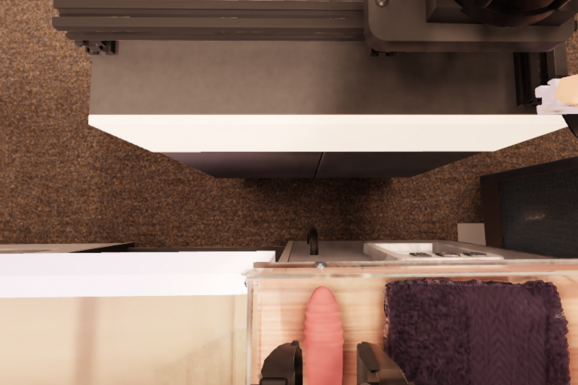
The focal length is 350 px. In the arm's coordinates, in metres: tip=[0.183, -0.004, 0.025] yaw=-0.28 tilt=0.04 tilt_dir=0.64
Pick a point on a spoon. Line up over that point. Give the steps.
Spoon: at (321, 329)
Going straight down, the gripper lands at: (327, 358)
Gap right in the picture: about -0.002 m
Gap up in the picture: about 0.016 m
Picture right, in the arm's axes = (cos(yaw), sin(yaw)) = (cos(-0.28), sin(-0.28)) = (0.961, -0.276)
Picture up, in the arm's axes = (-sin(yaw), cos(yaw)) = (0.276, 0.961)
Move = gap right * picture right + gap up * picture up = -0.002 * (0.961, -0.276) + 0.016 * (0.276, 0.961) = (0.002, 0.016) m
Target = tip + move = (0.183, -0.004) + (0.002, 0.016) = (0.185, 0.012) m
Distance to move = sqrt(0.002^2 + 0.016^2) = 0.016 m
Lined up already (within 0.02 m)? 0.016 < 0.02, so yes
